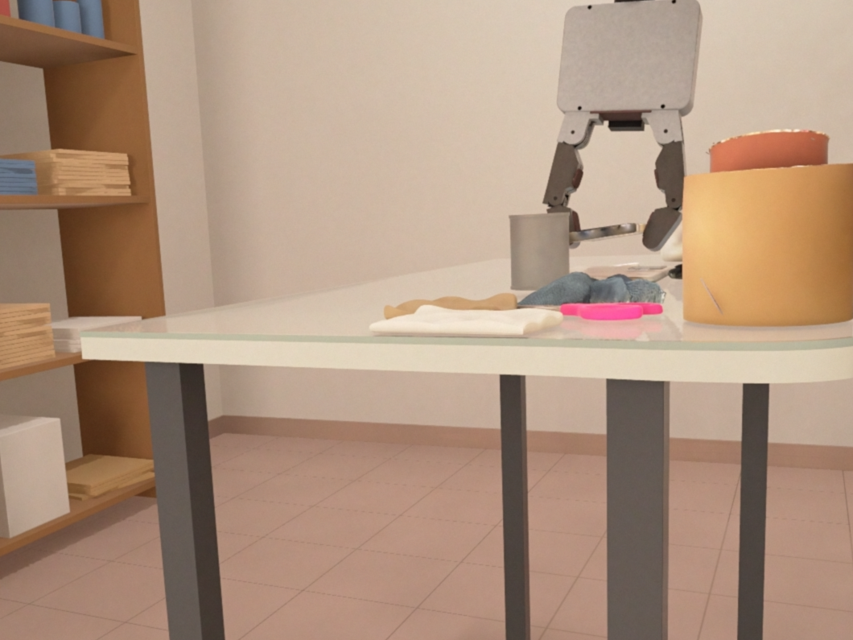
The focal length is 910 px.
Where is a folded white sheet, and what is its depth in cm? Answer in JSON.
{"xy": [442, 325], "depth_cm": 65.8}
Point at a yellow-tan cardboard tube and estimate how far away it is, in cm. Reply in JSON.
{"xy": [755, 271], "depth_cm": 60.7}
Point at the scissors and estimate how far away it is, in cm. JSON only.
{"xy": [607, 314], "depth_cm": 68.0}
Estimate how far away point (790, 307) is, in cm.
60.4
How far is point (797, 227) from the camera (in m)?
0.594
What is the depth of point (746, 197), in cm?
60.1
